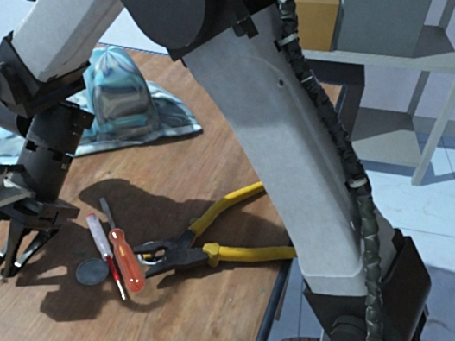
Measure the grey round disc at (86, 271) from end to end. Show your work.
Real size ≈ 3.8 cm
Endpoints: (75, 271), (108, 271)
Size in the image = 108 - 75 = 33 px
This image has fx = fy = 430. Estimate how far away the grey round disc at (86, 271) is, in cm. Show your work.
Distance = focal length · real size / size in the image = 430 · 3.8 / 33 = 49.5 cm
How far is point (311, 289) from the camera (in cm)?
31.8
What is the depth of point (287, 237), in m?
0.549
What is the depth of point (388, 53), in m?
1.540
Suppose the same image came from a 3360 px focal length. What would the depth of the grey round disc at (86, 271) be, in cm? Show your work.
Distance = focal length · real size / size in the image = 3360 · 3.8 / 33 = 386.9 cm
